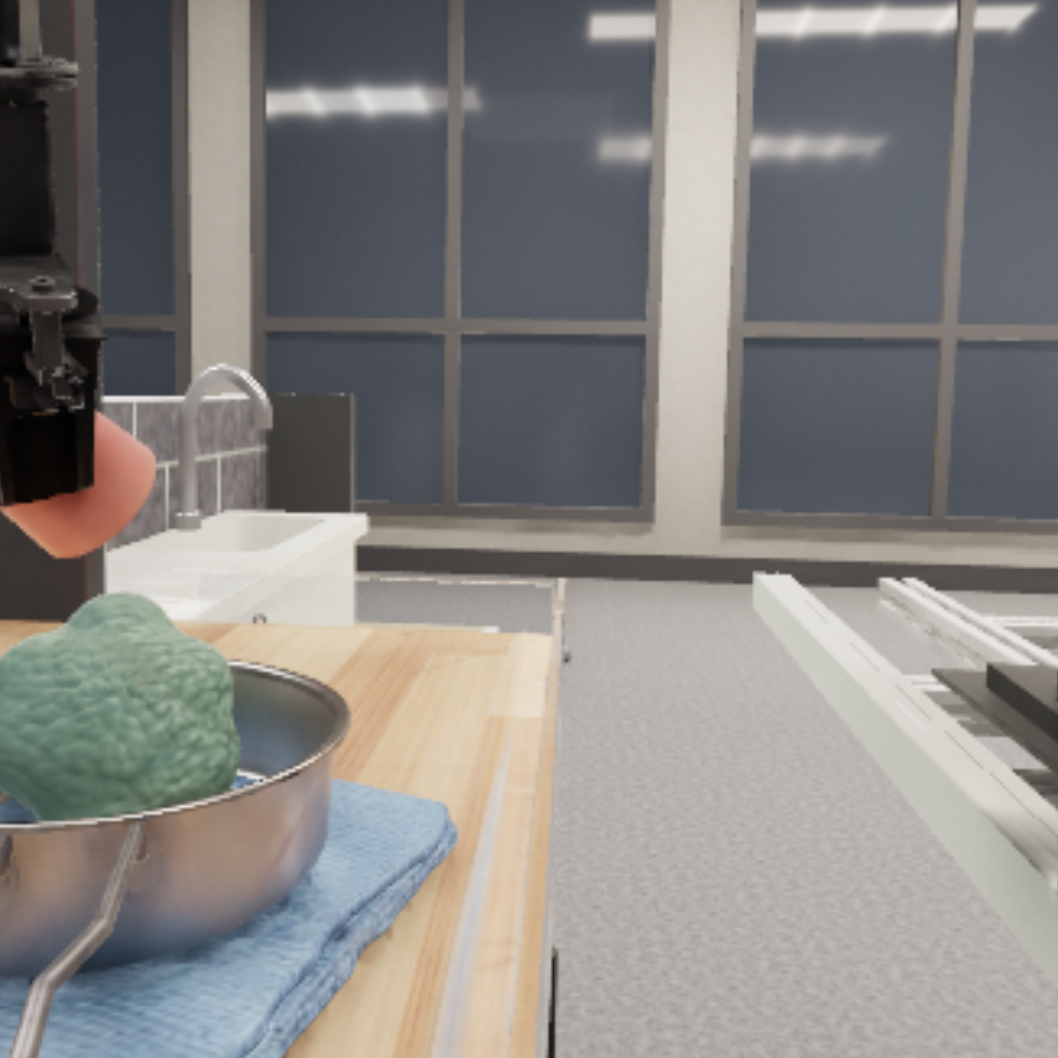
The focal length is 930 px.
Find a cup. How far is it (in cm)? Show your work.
Position in the image: (115, 455)
Edge pixels: (35, 540), (141, 441)
Size in pixels = √((141 - 35)² + (540 - 441)²) = 145 px
True size ≈ 4.1 cm
Distance from the camera = focal length · true size / size in pixels = 930 · 4.1 / 145 = 26.3 cm
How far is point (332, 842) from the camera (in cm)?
20.0
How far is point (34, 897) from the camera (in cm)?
14.7
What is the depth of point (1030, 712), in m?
0.292
